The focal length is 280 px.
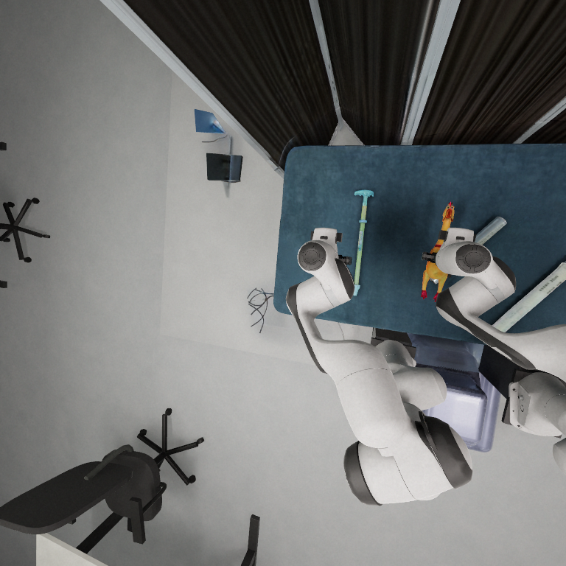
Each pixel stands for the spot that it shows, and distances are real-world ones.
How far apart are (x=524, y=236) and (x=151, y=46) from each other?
4.031ft

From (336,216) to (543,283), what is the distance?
0.749m

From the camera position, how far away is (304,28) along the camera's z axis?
987mm

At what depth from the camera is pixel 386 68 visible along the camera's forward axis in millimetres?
874

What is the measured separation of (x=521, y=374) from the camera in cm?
99.8

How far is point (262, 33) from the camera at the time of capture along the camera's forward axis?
81.7cm

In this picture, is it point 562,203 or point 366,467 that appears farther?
point 562,203

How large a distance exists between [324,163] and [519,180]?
0.693 m

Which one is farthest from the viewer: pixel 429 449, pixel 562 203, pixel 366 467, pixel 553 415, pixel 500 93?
pixel 562 203

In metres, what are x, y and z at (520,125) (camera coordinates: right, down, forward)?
(0.955, -0.632, 1.131)

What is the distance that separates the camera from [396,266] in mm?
1114

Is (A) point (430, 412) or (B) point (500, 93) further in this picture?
(A) point (430, 412)

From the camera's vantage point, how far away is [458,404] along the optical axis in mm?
1051

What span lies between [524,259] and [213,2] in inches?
47.18

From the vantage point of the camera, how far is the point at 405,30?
67.9 centimetres

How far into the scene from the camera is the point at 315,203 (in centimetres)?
119.7

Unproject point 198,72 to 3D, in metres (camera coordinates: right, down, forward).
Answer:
(-0.205, -0.512, 0.684)

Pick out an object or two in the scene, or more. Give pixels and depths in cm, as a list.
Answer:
- long white tube [533,299]: 95.5 cm
- shiny silvery roll [486,236]: 98.5 cm
